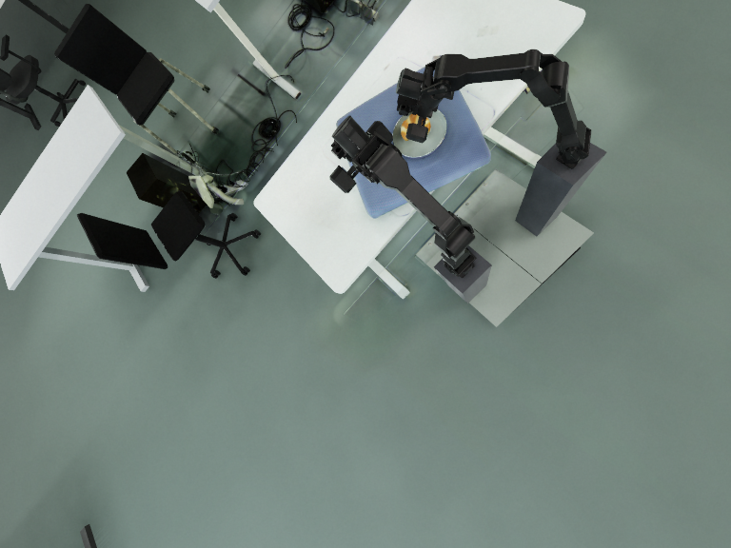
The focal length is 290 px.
> Range to the surface at column 503, row 517?
146 centimeters
> Of the office chair located at column 183, row 216 and the surface at column 433, row 181, which is a longer way from the camera?
the office chair located at column 183, row 216
> Which is the closer of the two, the surface at column 354, row 382 or the surface at column 477, row 414?
the surface at column 477, row 414
> Please tell me the depth of the surface at column 622, row 52 as seen from the camera.
159 centimeters
